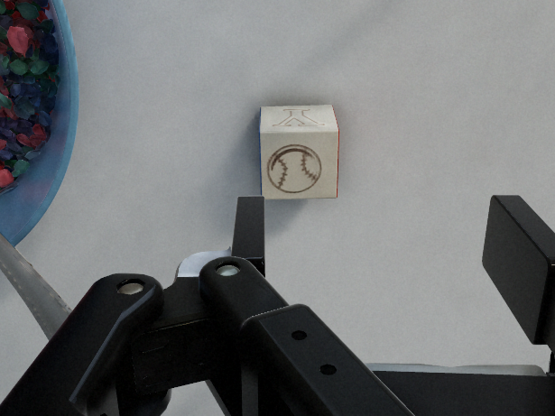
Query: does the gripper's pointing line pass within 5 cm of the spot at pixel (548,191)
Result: No.
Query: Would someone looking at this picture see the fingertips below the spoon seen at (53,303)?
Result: No.
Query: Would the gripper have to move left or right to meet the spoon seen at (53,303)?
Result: left
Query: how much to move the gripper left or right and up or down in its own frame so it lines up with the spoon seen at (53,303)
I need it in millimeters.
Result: 95 left, 33 down
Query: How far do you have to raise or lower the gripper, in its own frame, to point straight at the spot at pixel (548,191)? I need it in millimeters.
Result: 34 down
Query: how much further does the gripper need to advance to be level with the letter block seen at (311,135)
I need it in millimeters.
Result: 72
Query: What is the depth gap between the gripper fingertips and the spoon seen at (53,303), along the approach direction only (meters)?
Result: 0.008
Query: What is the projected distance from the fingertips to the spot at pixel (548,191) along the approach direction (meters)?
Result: 0.104
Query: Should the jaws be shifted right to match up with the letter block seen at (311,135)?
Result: No.
